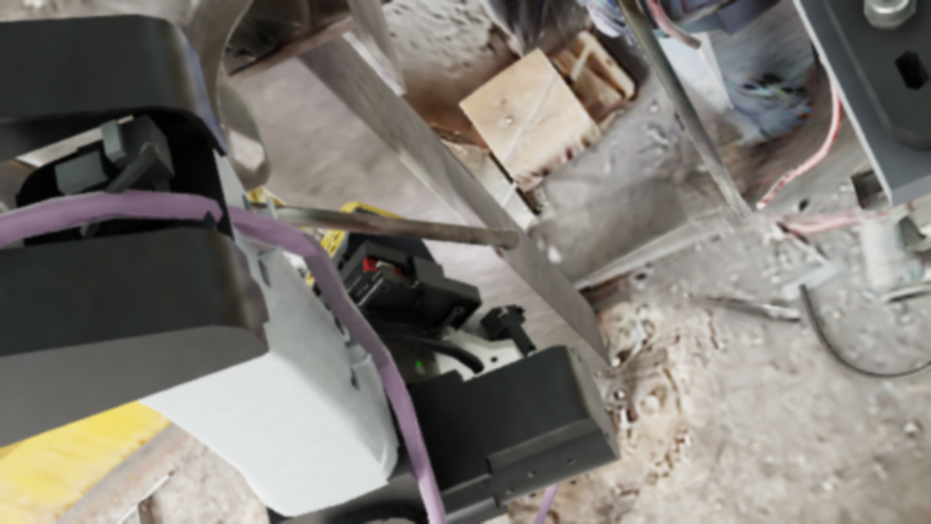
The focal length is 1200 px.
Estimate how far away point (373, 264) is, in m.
0.586
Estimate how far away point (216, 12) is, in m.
0.499
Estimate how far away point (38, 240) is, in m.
0.314
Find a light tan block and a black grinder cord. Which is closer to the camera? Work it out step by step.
Light tan block: pixel (540, 111), depth ≈ 138.6 cm
Black grinder cord: pixel (880, 379), depth ≈ 119.0 cm
Comparison: 119.0 < 138.6
Closer to the camera: black grinder cord
